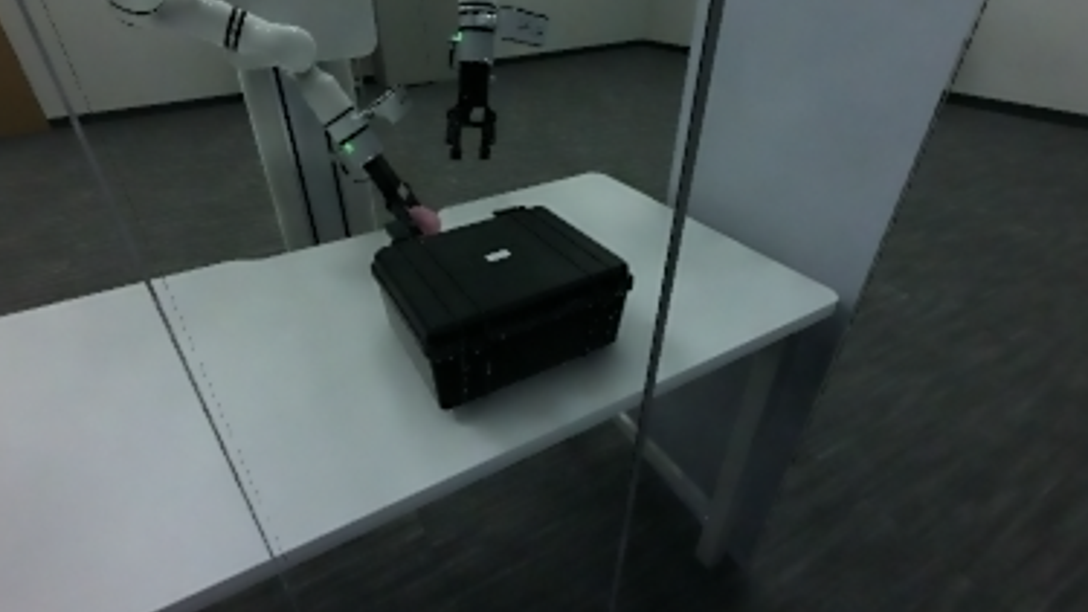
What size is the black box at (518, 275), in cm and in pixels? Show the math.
Physical size ≈ 28.3 cm
Opposite edges: (392, 328), (597, 243)
Apparent size = √((597 - 392)² + (328 - 243)²) = 222 px
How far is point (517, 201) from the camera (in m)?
1.095
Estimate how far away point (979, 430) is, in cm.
145.6
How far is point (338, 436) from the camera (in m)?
0.581
